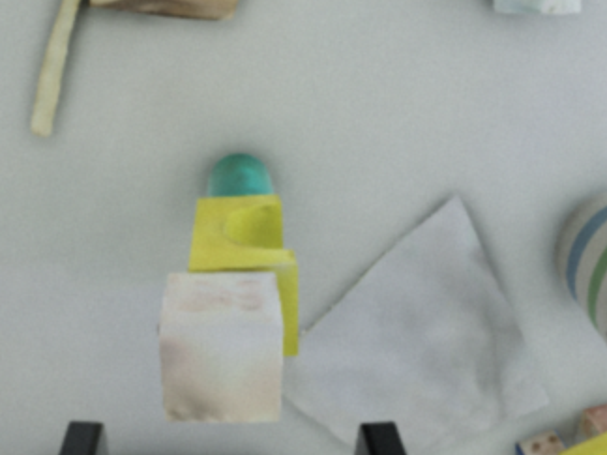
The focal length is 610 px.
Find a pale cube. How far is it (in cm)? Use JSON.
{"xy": [227, 358], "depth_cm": 13.8}
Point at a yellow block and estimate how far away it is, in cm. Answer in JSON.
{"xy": [250, 225], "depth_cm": 20.7}
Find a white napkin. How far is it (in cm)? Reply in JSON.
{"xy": [375, 364], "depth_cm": 31.3}
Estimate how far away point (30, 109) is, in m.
0.27
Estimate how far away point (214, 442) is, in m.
0.34
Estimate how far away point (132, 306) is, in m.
0.30
